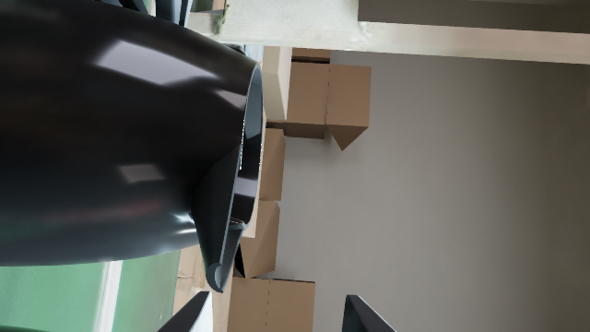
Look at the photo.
[request] Give the along-axis distance from the fingertip plane to the point at [241, 99].
[reply] About 2.9 inches
[request] How much more must the gripper move forward for its fingers to be level with the point at [192, 124]?
[reply] About 2.4 inches
[request] In the image from the wrist camera, what shift lines the gripper up on the point at [192, 124]?
[reply] 1.2 inches to the left; 1.2 inches up
[request] How far ahead of your fingertips is the point at [23, 122], counting only the way the gripper faces?
[reply] About 2.1 inches
